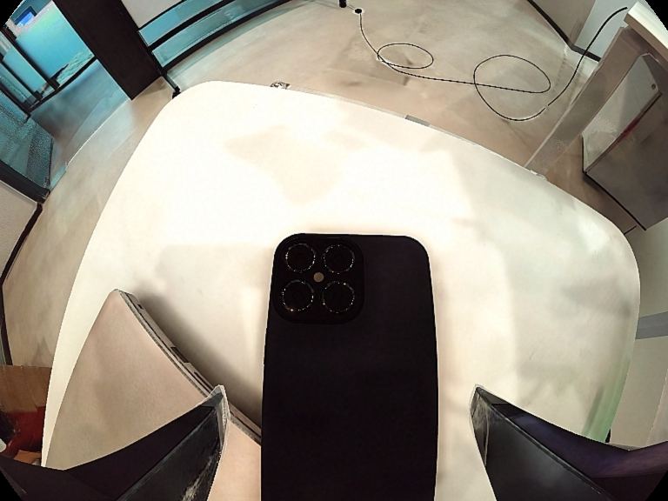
Q1. tell me up or down in the wrist image to point at the surface at (323, 137)
A1. Up

Q2. What's the distance between the gripper's fingertips and the black phone at (331, 375)?
A2. Approx. 1.2 inches

Q3. what's the side-to-side gap from the fingers to the surface at (108, 384)
A3. Left 5.9 inches

Q4. How far should the end effector advance along its axis to be level with the surface at (323, 137)?
A4. Approx. 4.7 inches

